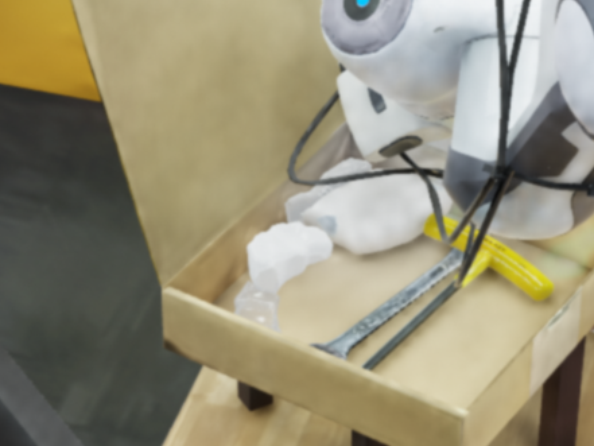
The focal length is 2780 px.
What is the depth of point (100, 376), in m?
3.239
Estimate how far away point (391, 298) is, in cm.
192.9
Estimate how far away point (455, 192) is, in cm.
171.8
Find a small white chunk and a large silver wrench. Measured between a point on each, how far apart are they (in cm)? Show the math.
Small white chunk: pixel (270, 247), depth ≈ 193.5 cm
Large silver wrench: pixel (356, 332), depth ≈ 189.8 cm
Difference in the image plane ≈ 8.3 cm
Depth difference = 193.5 - 189.8 = 3.7 cm
Distance = √(difference in the image plane² + depth difference²) = √(8.3² + 3.7²) = 9.1 cm
